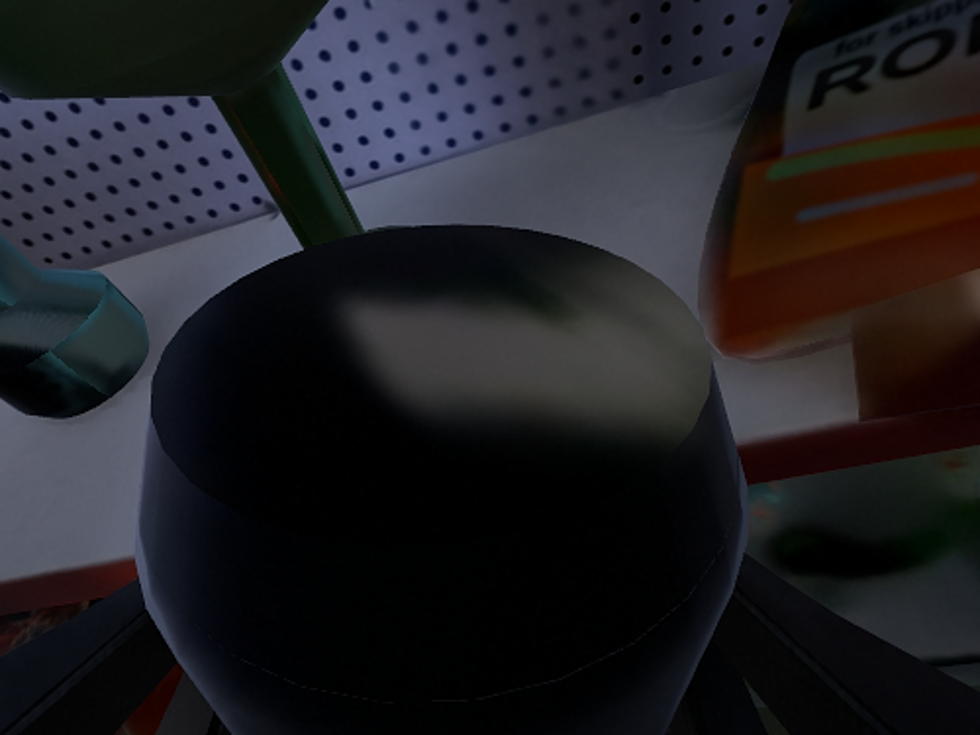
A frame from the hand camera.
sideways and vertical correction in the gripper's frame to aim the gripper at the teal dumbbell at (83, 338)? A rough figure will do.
Move the gripper 18 centimetres to the left and 4 centimetres down.

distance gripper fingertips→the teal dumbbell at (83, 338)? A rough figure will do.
Something like 24 centimetres.

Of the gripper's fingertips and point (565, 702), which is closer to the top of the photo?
The gripper's fingertips are closer to the top edge than point (565, 702).

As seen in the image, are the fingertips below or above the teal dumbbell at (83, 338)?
In the image, the fingertips are below the teal dumbbell at (83, 338).

